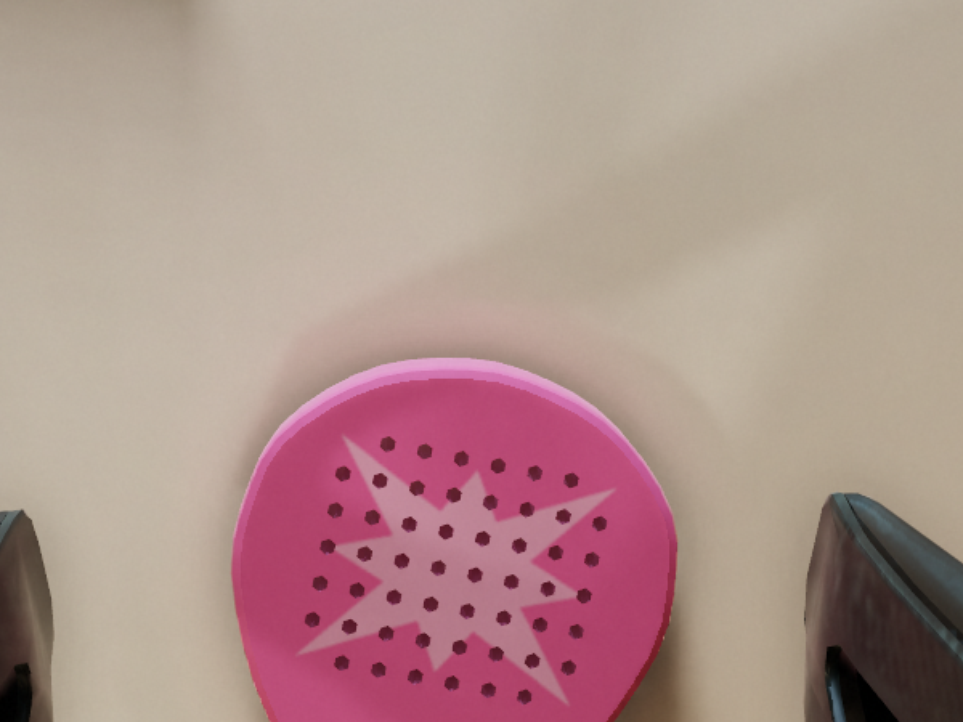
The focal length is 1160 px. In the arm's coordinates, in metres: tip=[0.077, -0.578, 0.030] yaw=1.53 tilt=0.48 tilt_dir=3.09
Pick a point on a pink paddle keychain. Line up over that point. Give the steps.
Pink paddle keychain: pixel (442, 491)
Where the gripper would land: (425, 523)
Gap right in the picture ≈ 0.002 m
Gap up in the picture ≈ 0.003 m
Picture right, in the arm's axes = (cos(yaw), sin(yaw)) = (cos(1.53), sin(1.53)) = (0.041, 0.999)
Picture up, in the arm's axes = (-sin(yaw), cos(yaw)) = (-0.999, 0.041)
Move = gap right × picture right + gap up × picture up = 0.002 × (0.041, 0.999) + 0.003 × (-0.999, 0.041) = (-0.003, 0.002) m
New position = tip + move = (0.077, -0.578) + (-0.003, 0.002) = (0.074, -0.576) m
Length of the move = √((-0.003)² + 0.002²) = 0.004 m
Lined up before the move (within 0.02 m)? 0.004 < 0.02, so yes
